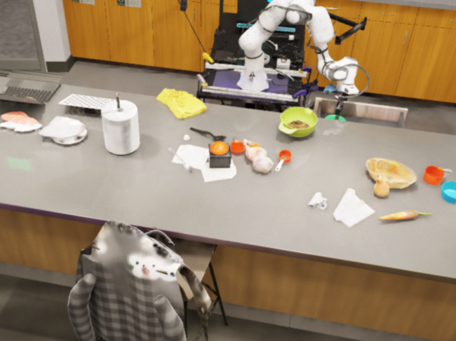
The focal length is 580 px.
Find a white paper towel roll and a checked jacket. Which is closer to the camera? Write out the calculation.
White paper towel roll: at (116, 131), depth: about 272.5 cm
Checked jacket: at (114, 287), depth: about 236.0 cm
Comparison: 236.0 < 272.5
Closer to the camera: checked jacket
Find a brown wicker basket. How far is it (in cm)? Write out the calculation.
Position in the image: (397, 174)
Edge pixels: (367, 160), (410, 184)
Apparent size = sqrt((410 - 367)^2 + (184 - 160)^2) = 49 px
True size: about 22.9 cm
Distance = focal length * true size / apparent size = 580 * 22.9 / 49 = 271.1 cm
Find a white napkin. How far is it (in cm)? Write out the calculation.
Position in the image: (200, 158)
Edge pixels: (176, 152), (206, 159)
Apparent size = sqrt((206 - 176)^2 + (159 - 152)^2) = 31 px
True size: about 15.9 cm
Distance = focal length * true size / apparent size = 580 * 15.9 / 31 = 297.5 cm
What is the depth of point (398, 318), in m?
3.064
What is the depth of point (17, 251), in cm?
339.0
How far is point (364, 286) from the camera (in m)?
2.951
